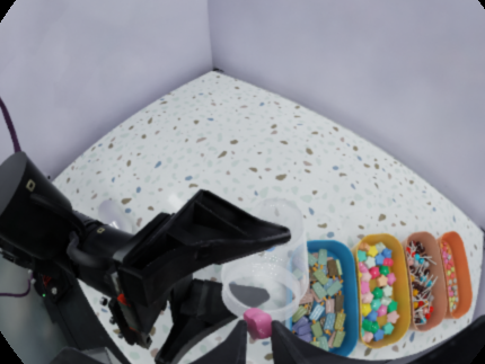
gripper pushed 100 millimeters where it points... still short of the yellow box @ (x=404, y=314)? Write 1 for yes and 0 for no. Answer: 0
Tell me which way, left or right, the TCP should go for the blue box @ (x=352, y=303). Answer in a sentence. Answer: Relative to the gripper, the blue box @ (x=352, y=303) is on the right.
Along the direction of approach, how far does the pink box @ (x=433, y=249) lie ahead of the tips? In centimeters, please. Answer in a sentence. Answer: The approach-axis offset between the TCP and the pink box @ (x=433, y=249) is 13.2 centimeters.
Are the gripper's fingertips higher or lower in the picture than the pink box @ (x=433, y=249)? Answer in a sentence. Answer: The gripper's fingertips are lower in the picture.
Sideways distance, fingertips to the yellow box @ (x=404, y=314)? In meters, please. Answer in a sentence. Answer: The left/right gap between the gripper fingers and the yellow box @ (x=404, y=314) measures 0.249 meters to the right.
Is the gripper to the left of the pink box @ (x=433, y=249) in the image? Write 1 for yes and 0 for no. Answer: 1
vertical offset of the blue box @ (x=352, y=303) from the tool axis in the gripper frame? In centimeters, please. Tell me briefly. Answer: It's 13.1 centimeters down.
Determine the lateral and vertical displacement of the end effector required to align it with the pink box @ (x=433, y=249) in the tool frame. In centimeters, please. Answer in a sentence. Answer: Move the gripper 36.2 centimeters to the right and 9.9 centimeters down.
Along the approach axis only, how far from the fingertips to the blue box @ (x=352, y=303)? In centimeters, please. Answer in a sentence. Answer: The approach depth from the fingertips to the blue box @ (x=352, y=303) is about 9.1 centimeters.
